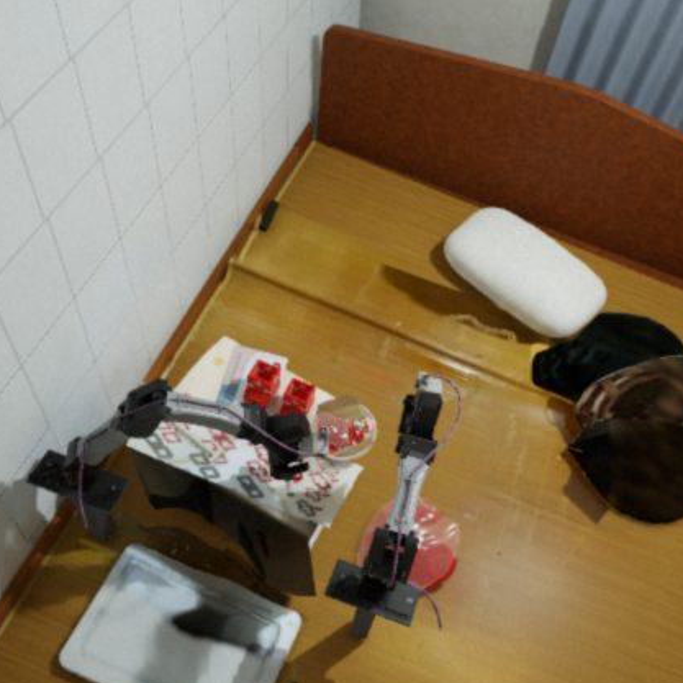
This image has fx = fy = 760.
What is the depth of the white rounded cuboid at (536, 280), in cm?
287.1
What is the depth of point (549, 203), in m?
3.088
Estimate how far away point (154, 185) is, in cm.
210.5
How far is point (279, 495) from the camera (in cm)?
200.7
